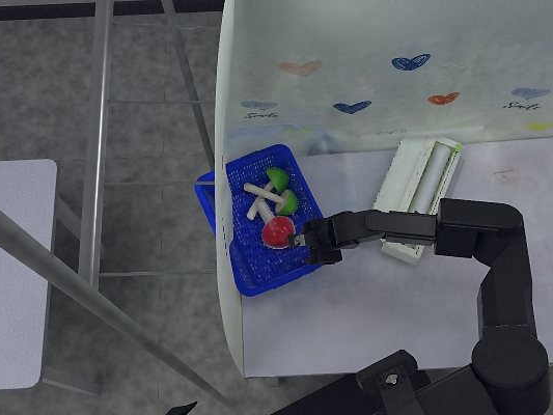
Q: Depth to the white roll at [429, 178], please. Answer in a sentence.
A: Seen from the camera, the white roll at [429, 178] lies at a depth of 1.74 metres.
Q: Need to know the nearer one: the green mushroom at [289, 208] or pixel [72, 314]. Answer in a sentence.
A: Looking at the green mushroom at [289, 208] and pixel [72, 314], what sits nearer the lens is the green mushroom at [289, 208].
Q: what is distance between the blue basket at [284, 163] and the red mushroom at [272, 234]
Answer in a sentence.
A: The Euclidean distance from the blue basket at [284, 163] to the red mushroom at [272, 234] measures 0.21 metres.
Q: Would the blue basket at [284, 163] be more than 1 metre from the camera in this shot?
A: Yes
